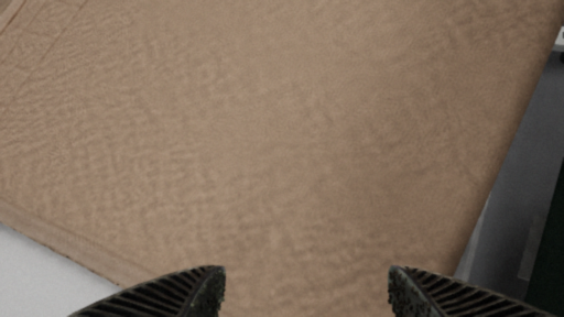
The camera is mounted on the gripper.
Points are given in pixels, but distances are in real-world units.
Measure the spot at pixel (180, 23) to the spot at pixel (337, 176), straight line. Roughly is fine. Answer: They're about 0.16 m apart.
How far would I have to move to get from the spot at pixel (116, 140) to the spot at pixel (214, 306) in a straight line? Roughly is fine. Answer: ~0.21 m
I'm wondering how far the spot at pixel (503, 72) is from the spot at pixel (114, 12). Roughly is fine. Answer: roughly 0.26 m
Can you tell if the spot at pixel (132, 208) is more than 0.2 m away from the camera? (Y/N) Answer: Y.
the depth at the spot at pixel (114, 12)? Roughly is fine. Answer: The spot at pixel (114, 12) sits about 0.40 m away.
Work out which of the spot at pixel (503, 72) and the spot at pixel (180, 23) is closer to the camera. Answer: Closer: the spot at pixel (503, 72)
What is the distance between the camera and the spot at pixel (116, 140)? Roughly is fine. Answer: 0.35 m or so.
